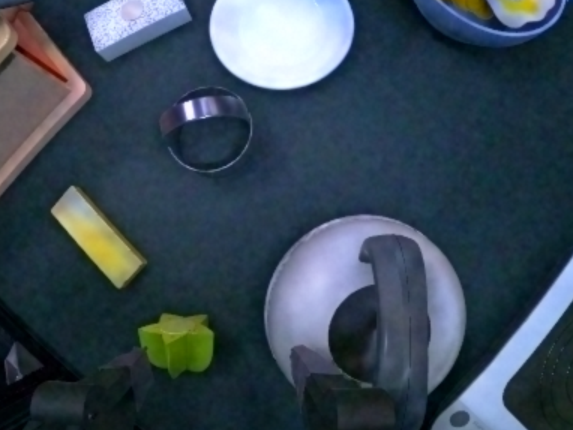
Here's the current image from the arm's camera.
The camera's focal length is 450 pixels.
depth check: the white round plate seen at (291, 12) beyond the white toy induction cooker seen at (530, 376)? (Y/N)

Y

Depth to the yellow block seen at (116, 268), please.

280 millimeters

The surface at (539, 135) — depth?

287 millimeters

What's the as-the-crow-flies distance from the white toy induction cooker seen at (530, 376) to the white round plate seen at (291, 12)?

294 millimeters

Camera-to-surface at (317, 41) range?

291 millimeters

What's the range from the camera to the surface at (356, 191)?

289 millimeters

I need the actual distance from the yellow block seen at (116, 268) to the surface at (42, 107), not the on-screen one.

126 millimeters

